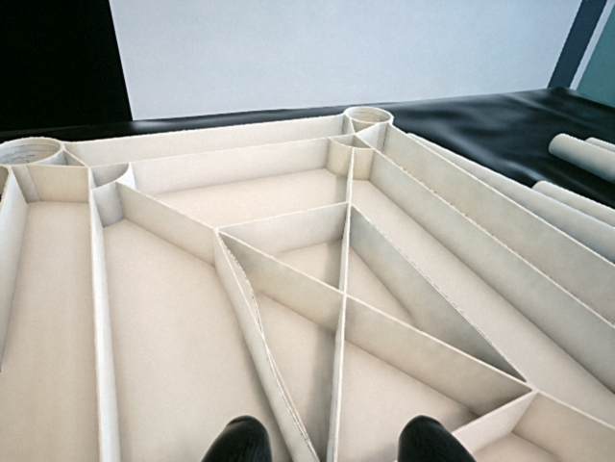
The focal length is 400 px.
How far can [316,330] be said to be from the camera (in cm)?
24.8

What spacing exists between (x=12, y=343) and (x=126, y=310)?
6.1cm

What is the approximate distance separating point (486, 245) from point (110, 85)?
1.749ft

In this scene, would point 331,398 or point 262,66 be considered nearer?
point 331,398

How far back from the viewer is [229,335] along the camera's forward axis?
24.1 centimetres

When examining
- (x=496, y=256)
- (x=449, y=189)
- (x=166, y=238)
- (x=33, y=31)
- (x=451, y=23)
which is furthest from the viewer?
(x=451, y=23)

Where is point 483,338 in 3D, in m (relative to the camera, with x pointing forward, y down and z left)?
(0.207, 0.056, -0.092)

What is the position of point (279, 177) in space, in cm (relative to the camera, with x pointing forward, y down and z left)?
(40.8, -5.5, 2.9)

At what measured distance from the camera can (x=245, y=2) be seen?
0.556m

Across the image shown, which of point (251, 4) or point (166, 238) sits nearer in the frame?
point (166, 238)

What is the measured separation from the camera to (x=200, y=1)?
1.756ft

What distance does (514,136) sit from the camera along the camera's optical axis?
558 millimetres

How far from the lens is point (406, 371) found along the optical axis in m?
0.225

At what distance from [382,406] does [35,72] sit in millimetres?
720

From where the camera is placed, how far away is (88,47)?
0.521m

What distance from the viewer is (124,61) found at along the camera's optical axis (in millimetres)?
542

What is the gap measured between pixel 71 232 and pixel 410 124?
1.472 ft
